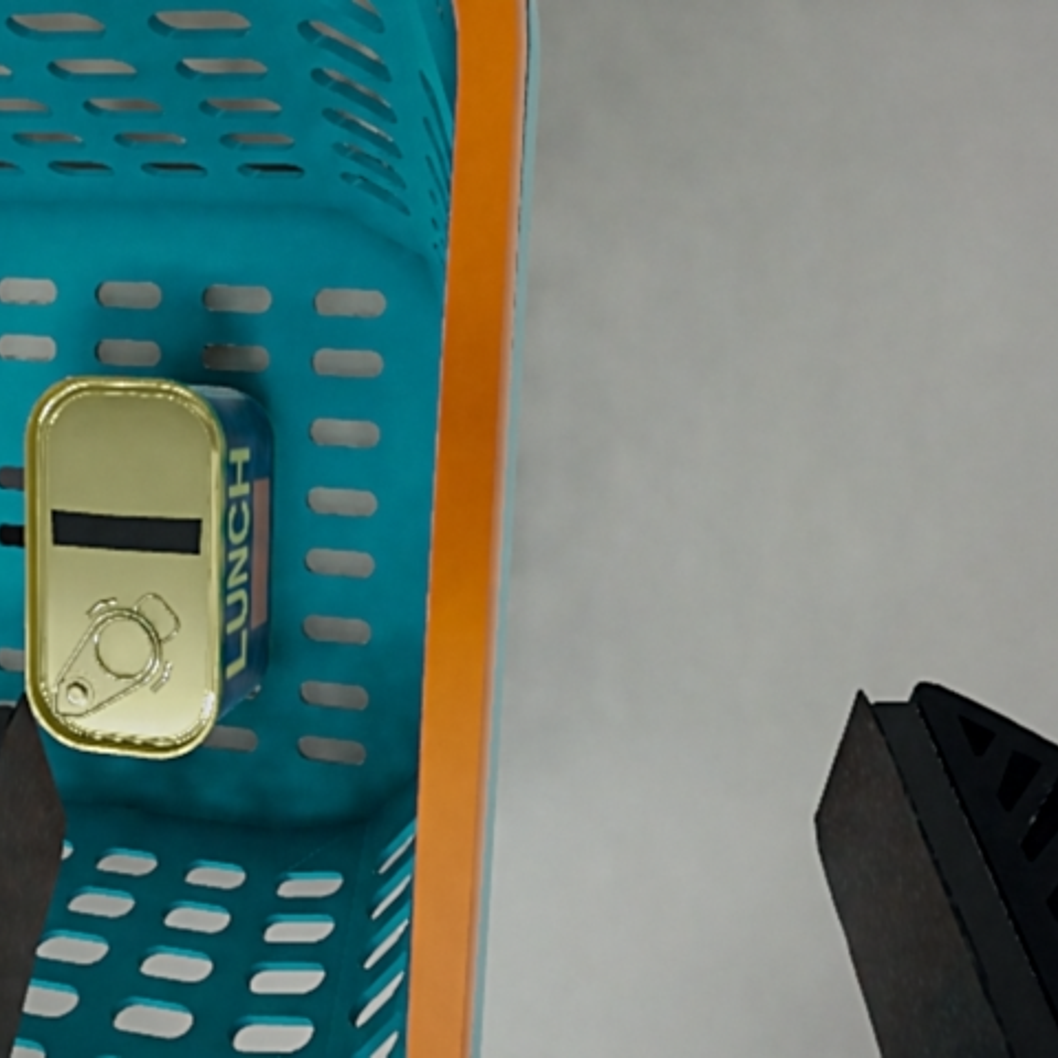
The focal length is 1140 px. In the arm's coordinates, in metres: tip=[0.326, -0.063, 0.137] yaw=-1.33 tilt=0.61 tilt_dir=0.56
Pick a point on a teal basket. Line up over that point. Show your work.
Teal basket: at (446, 602)
Going straight down, the gripper lands at: (594, 513)
Error right in the picture ≈ -0.009 m
Error up in the picture ≈ 0.005 m (as if seen from straight overhead; perspective puts the point's pixel below the landing spot)
Picture right, in the arm's axes = (cos(yaw), sin(yaw)) = (cos(-1.33), sin(-1.33)) = (0.238, -0.971)
Picture up, in the arm's axes = (-sin(yaw), cos(yaw)) = (0.971, 0.238)
Move = error right × picture right + error up × picture up = -0.009 × (0.238, -0.971) + 0.005 × (0.971, 0.238) = (0.003, 0.010) m
Target = tip + move = (0.326, -0.063) + (0.003, 0.010) = (0.329, -0.053) m
Length of the move = √(0.003² + 0.010²) = 0.010 m
Lined up to begin with (within 0.02 m)? 0.010 < 0.02, so yes
